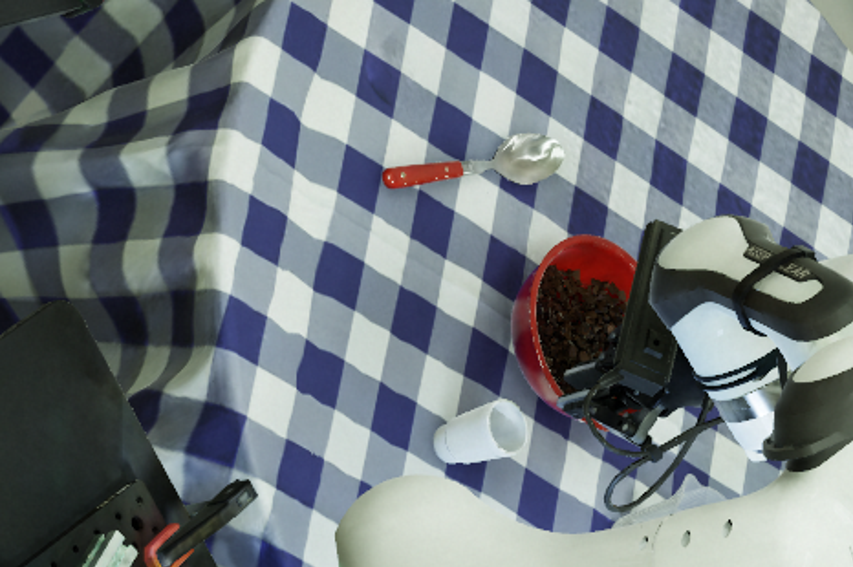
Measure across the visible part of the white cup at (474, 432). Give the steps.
Actual size ≈ 7.5 cm
Edges: (434, 440), (526, 423)
Size in the image = √((526 - 434)² + (440 - 423)²) = 94 px
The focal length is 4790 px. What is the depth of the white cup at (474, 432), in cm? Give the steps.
Depth = focal length × actual size / size in the image = 4790 × 7.5 / 94 = 382.2 cm
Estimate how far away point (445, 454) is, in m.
3.757
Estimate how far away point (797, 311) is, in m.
3.290
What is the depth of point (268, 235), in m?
3.676
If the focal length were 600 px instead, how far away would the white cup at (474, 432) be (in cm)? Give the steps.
Depth = focal length × actual size / size in the image = 600 × 7.5 / 94 = 47.9 cm
